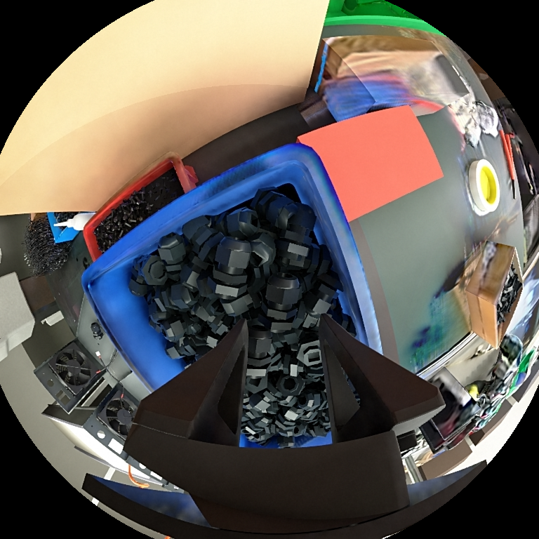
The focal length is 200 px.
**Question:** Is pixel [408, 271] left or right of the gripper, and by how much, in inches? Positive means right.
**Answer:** +7.8

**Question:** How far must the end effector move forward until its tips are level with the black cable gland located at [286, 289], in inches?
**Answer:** 0.2

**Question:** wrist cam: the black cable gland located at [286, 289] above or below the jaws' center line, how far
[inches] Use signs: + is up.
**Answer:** +0.8

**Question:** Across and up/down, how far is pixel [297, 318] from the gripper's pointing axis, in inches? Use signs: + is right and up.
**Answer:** (+0.4, -0.4)

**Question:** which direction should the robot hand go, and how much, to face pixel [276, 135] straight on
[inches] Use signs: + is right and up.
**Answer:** (-0.1, +4.9)

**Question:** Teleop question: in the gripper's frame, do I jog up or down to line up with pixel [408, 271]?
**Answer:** down

